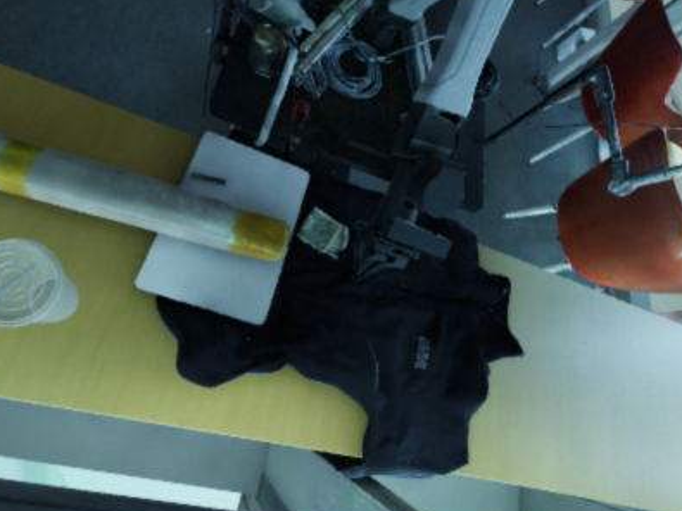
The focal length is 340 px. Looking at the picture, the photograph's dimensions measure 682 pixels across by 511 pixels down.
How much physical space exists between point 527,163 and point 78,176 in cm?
225.5

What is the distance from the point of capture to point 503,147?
208.0cm

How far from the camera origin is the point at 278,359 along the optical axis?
1.618 feet

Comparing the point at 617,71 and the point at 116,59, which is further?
the point at 617,71

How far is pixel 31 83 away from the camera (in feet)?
1.659

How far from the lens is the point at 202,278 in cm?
50.2

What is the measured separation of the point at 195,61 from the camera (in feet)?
4.725

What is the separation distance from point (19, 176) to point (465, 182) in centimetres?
77.6

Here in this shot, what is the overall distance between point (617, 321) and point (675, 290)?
0.707 metres

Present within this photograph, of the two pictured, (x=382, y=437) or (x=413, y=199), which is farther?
(x=382, y=437)

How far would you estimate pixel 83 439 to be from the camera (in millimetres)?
898

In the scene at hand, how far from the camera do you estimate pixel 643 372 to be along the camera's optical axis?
0.869 m

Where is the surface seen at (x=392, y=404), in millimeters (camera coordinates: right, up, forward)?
(81, -250, 566)

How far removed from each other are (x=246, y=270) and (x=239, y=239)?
2.61 inches

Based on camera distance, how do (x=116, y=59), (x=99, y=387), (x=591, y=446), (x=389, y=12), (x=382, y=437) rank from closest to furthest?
(x=99, y=387)
(x=382, y=437)
(x=389, y=12)
(x=591, y=446)
(x=116, y=59)

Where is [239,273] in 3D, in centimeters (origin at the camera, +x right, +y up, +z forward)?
(-16.6, -3.0, 52.6)

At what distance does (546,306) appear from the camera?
0.808 metres
